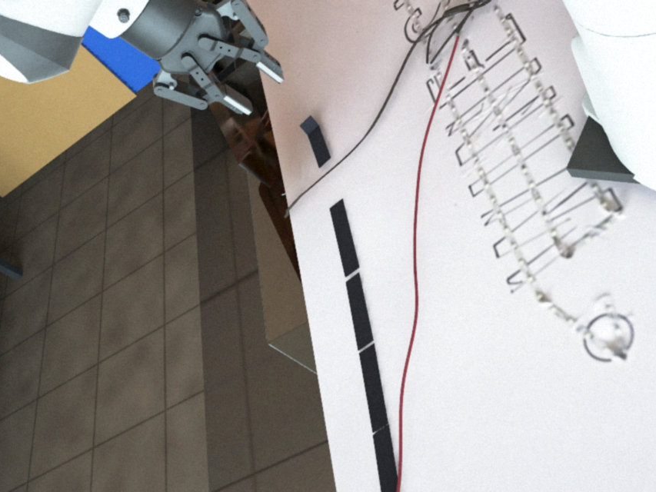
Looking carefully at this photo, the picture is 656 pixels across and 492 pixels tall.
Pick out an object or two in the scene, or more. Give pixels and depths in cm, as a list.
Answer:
- black strip (346, 237): 73.7 cm

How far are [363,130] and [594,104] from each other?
0.30 metres

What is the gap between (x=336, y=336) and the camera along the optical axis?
0.69m

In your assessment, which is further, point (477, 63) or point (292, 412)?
point (292, 412)

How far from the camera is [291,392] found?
188.7 cm

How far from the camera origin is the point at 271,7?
3.299ft

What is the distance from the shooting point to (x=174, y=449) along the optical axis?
203.2cm

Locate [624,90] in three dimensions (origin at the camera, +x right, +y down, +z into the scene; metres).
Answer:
(0.176, -0.093, 0.447)

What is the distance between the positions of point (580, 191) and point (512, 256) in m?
0.07

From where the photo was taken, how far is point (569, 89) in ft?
2.01

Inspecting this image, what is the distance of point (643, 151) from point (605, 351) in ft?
0.44

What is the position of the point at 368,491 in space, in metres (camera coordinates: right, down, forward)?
(0.032, 0.195, 0.593)

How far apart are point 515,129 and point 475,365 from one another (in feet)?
0.68

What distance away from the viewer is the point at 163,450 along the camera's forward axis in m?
2.06

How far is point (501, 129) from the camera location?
2.129 ft

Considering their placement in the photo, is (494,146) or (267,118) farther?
(267,118)

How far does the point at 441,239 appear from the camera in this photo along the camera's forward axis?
0.65 metres

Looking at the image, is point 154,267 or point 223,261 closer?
point 223,261
